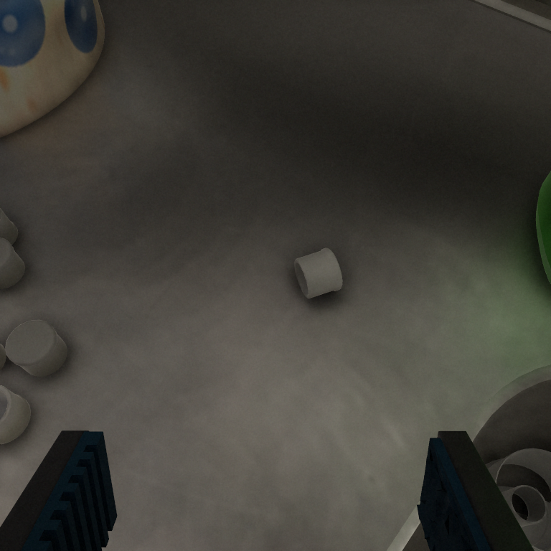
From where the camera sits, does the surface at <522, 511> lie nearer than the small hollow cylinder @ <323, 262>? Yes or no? No.
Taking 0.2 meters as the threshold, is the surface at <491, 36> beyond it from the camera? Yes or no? Yes.
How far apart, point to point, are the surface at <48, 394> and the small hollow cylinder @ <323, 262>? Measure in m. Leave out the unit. 0.133
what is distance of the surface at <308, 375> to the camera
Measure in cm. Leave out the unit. 21.6
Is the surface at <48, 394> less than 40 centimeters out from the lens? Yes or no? Yes.
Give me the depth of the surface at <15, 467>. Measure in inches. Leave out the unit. 7.8
